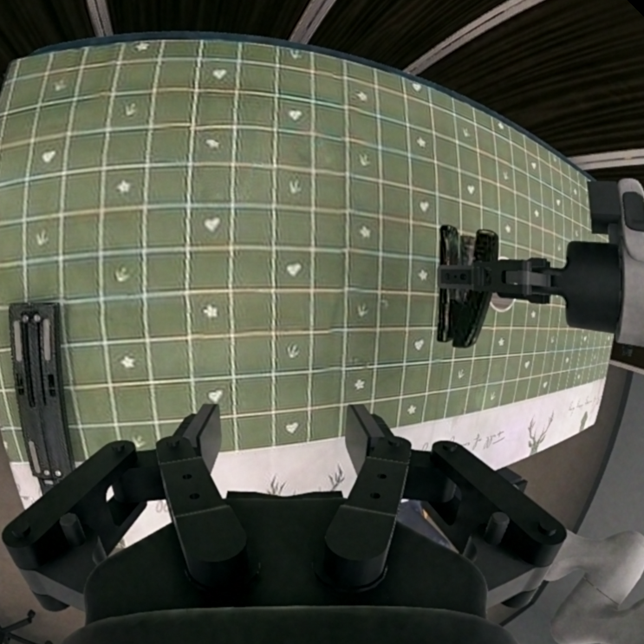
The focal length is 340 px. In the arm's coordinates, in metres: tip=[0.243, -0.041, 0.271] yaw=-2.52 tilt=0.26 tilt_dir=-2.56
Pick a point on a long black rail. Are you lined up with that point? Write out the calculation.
Long black rail: at (44, 447)
Where the gripper would land: (227, 335)
Offset right in the picture ≈ -0.242 m
Offset up in the picture ≈ -0.121 m
Picture right, in the arm's axes = (cos(yaw), sin(yaw)) = (cos(-2.52), sin(-2.52)) = (-0.813, -0.582)
Picture up, in the arm's axes = (-sin(yaw), cos(yaw)) = (0.582, -0.813)
Move = offset right · picture right + offset up · picture up = -0.242 · (-0.813, -0.582) + (-0.121) · (0.582, -0.813) = (0.126, 0.239) m
Target = tip + move = (0.243, -0.041) + (0.126, 0.239) = (0.369, 0.198) m
Distance to move = √(0.126² + 0.239²) = 0.270 m
Lined up (within 0.02 m)? 0.270 ≥ 0.02, so no
